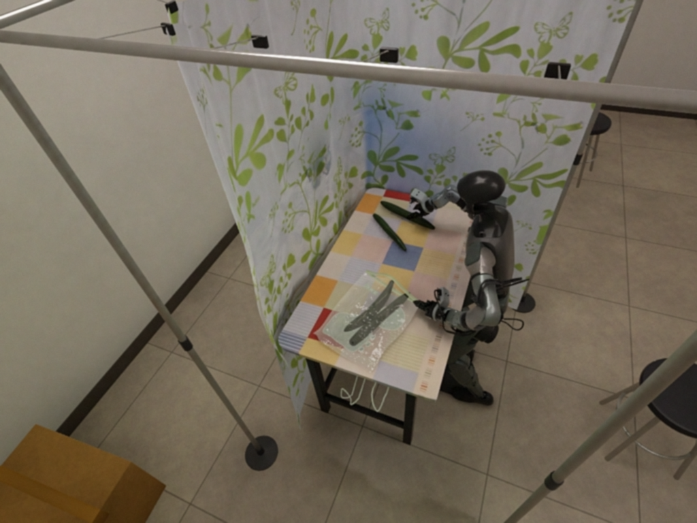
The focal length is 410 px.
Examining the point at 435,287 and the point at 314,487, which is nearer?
the point at 435,287

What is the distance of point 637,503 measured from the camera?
5.580 ft

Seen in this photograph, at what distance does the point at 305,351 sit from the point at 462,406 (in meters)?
1.009

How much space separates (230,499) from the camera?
1826mm

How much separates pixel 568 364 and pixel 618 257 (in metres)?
0.935

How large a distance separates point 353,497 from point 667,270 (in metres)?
2.303

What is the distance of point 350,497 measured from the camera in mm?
1795

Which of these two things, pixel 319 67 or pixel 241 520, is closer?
pixel 319 67

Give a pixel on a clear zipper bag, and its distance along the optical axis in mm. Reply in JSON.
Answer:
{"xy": [379, 314], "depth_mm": 1472}

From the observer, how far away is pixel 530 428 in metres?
1.937

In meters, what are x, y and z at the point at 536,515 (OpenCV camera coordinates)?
(0.786, 1.065, 1.698)

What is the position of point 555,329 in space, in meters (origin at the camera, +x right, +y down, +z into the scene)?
(1.168, 0.383, 2.291)

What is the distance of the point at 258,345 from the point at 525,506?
1.638 meters

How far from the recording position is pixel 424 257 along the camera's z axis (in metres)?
1.728

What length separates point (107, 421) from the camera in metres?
2.119

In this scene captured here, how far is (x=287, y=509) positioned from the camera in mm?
1781

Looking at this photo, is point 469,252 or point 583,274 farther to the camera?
point 583,274

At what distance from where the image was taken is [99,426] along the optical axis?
82.77 inches
